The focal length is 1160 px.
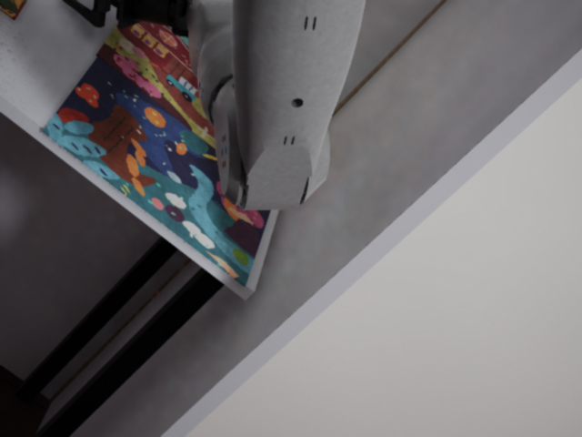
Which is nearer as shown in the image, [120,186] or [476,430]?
[120,186]

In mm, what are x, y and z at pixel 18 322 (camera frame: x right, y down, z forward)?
(-487, 186, 2080)

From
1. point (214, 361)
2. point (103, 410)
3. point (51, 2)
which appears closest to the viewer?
point (214, 361)

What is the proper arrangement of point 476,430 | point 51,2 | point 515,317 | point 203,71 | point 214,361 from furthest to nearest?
point 476,430, point 515,317, point 51,2, point 214,361, point 203,71

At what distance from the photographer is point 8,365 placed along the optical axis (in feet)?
6.997

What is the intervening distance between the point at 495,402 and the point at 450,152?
924mm

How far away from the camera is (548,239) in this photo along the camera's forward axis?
1.856 metres

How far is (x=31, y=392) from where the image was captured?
2.100 meters

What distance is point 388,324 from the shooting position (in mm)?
1979

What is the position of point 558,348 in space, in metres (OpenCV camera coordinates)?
(0.450, 0.218, 1.956)

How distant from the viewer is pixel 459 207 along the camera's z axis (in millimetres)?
1849

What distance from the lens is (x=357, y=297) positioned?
196.1 cm

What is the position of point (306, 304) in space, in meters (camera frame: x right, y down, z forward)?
(0.017, 0.095, 1.291)

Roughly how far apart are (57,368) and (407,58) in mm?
869

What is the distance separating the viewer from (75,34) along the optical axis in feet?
5.076

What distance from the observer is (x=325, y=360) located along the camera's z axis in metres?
2.036

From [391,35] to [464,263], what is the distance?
0.411 m

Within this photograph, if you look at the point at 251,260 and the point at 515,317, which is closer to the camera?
the point at 251,260

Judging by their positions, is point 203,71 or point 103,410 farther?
point 103,410

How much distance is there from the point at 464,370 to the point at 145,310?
55.7cm

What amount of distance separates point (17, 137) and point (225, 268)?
2.067 ft

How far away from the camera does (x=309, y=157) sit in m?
1.084

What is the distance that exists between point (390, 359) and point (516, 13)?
2.708 ft
